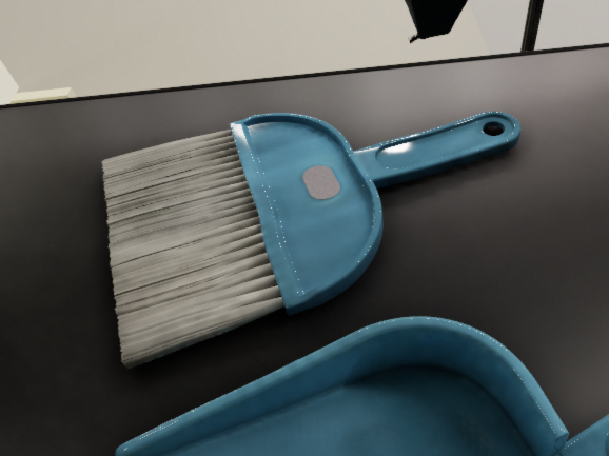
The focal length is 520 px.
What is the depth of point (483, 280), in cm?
21.8
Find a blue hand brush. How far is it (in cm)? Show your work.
Location: (214, 196)
Endpoints: (110, 266), (515, 145)
Apparent size = sqrt((515 - 110)^2 + (266 - 145)^2) = 423 px
Real size ≈ 19.7 cm
Distance from the camera = focal length * real size / apparent size = 520 * 19.7 / 423 = 24.2 cm
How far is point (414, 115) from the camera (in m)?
0.29
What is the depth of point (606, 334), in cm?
19.9
